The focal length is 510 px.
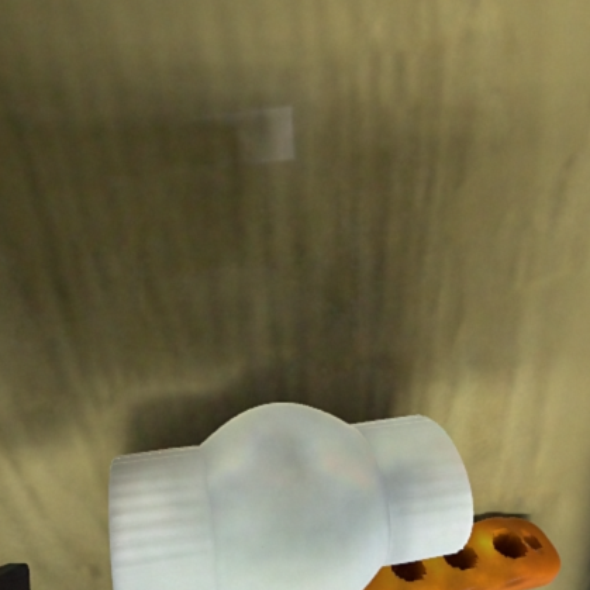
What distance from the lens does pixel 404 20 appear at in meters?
0.10

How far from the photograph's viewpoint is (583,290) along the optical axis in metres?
0.14

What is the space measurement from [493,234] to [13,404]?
0.12 m

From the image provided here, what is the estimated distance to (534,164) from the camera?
0.12 meters

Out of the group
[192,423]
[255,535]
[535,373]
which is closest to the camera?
[255,535]

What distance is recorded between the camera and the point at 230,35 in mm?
91

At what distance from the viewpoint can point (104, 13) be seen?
84 millimetres

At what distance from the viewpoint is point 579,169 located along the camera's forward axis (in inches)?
4.76

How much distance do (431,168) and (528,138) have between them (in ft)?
0.07

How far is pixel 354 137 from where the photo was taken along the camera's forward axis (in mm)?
104

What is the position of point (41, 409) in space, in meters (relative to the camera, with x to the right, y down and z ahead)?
(-0.056, 0.025, 0.107)

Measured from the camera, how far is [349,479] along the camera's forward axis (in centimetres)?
9.4

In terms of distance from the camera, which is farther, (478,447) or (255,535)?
(478,447)

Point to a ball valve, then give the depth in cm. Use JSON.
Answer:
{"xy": [393, 497], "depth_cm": 9.9}

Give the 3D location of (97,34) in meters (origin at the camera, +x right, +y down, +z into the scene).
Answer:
(-0.034, -0.045, 0.085)

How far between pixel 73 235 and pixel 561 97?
105 mm

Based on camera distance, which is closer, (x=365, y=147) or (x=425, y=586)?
(x=365, y=147)

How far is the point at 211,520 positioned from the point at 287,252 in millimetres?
55
